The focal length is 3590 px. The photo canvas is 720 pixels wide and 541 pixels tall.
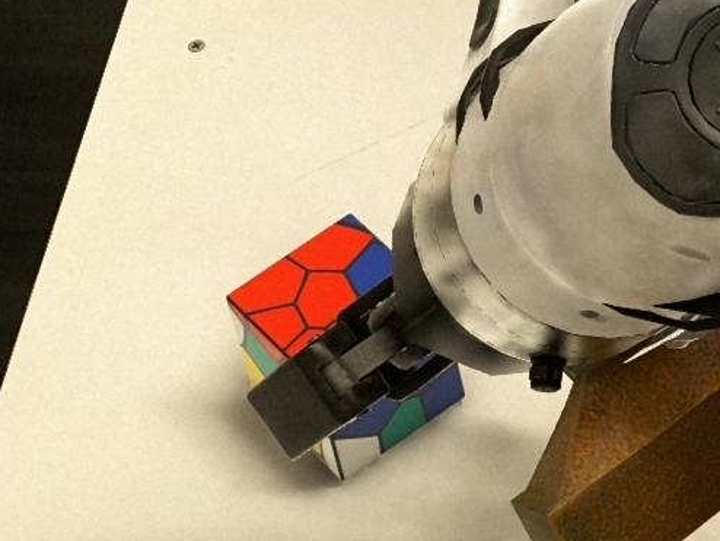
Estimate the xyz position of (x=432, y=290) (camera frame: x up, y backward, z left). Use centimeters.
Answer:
(-0.6, -108.0, -2.2)

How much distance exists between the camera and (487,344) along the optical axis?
1082 mm

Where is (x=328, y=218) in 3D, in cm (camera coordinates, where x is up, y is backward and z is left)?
(2.0, -138.6, 1.2)

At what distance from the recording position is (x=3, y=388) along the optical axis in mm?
1357

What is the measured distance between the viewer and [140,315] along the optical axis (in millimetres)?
1369

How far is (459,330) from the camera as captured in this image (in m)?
1.08

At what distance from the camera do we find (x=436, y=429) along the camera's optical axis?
1310mm

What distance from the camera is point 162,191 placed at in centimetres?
140.9

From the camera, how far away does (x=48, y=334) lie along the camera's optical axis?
137.1cm

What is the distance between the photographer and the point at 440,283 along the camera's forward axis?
3.434 feet

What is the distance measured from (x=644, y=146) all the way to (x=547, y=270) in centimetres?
8.3

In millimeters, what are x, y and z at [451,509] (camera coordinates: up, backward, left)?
(-85, -1286, -33)

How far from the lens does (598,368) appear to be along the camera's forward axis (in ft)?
3.49

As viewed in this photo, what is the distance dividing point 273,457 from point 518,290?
32.5cm
